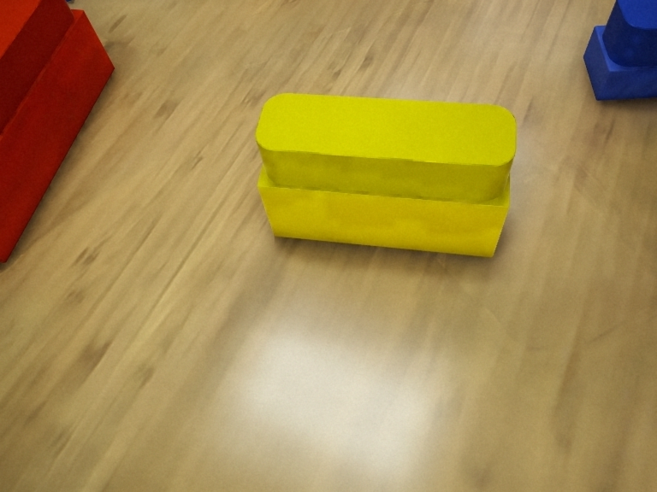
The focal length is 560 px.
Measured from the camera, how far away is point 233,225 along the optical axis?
0.836 feet

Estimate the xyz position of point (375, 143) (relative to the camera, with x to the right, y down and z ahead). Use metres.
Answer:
(0.017, -0.036, 0.196)

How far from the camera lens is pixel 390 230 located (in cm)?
22.9

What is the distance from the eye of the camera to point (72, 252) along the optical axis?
256 mm

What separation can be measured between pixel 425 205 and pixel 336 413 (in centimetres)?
8.4

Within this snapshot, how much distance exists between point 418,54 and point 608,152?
10.8 centimetres

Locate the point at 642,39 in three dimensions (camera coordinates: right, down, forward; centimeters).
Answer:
(13.5, -8.9, 24.2)

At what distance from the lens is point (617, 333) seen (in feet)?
0.702

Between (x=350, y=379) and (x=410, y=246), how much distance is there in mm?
62

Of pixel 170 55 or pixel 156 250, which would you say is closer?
pixel 156 250

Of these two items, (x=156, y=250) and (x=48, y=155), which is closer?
(x=156, y=250)

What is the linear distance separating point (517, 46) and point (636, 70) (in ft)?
0.206

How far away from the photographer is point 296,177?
21.0cm

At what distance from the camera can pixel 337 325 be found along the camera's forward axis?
0.742 feet

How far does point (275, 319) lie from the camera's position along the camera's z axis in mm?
230

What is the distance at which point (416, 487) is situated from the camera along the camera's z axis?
194 millimetres

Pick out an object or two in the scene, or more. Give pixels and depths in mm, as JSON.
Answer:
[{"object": "yellow block", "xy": [353, 145], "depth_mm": 196}]

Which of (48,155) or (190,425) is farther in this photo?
(48,155)
